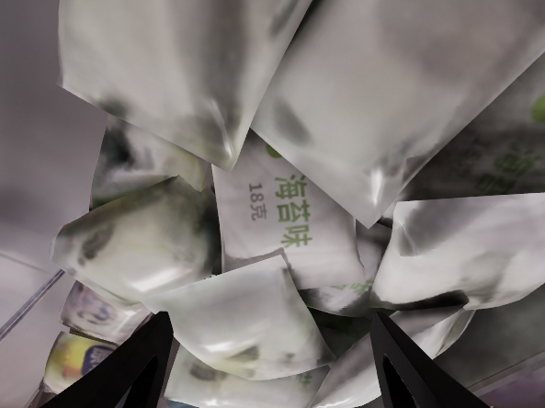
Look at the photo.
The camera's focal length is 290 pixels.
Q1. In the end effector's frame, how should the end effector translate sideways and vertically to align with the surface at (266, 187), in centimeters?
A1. Aligning the claw with the surface at (266, 187) in gripper coordinates takes 0.3 centimeters left and 3.7 centimeters up.

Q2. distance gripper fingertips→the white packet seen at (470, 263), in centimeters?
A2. The gap is 8.0 centimeters.

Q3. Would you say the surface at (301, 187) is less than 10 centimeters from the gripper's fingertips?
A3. Yes

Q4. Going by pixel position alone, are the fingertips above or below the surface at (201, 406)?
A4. The fingertips appear above the surface at (201, 406) in the photo.

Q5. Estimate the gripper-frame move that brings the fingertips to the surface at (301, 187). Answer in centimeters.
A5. Using the gripper's own axes, the move from the fingertips to the surface at (301, 187) is 1.4 centimeters right, 3.7 centimeters up and 4.6 centimeters forward.

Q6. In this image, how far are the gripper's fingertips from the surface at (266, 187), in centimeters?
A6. The fingertips are 5.9 centimeters from the surface at (266, 187).

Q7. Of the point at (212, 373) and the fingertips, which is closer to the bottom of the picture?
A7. The point at (212, 373) is nearer the bottom of the picture than the fingertips.

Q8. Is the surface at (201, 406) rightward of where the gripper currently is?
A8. No

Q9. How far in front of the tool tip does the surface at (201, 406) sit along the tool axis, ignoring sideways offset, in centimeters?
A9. About 2.0 centimeters, forward only.

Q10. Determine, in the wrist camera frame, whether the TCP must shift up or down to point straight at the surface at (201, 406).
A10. Down, in the image.

